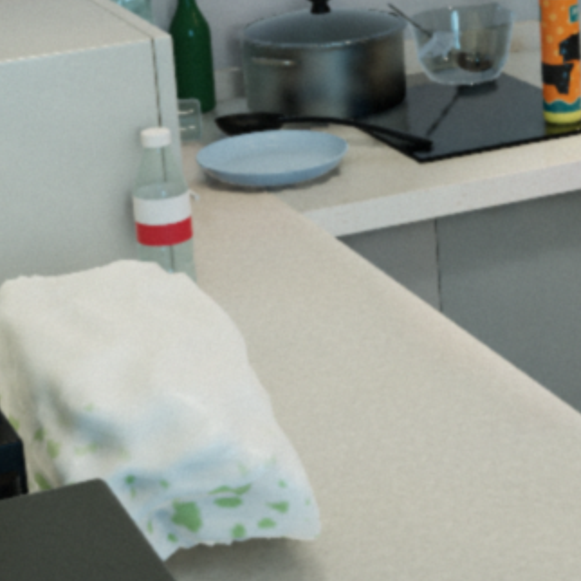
So how far away from us is the clear glass pot at (461, 47) in this picture?
Answer: 2.90 m
What's the clear glass pot at (461, 47)'s width?
Answer: 0.14 m
Could you estimate how far the water bottle at (172, 240) is from the camera?
Answer: 2.05 m
How far is the water bottle at (172, 240) to the clear glass pot at (461, 47)?
Answer: 0.93 m
How far back from the lens is the pale blue plate?
Answer: 2.62 m
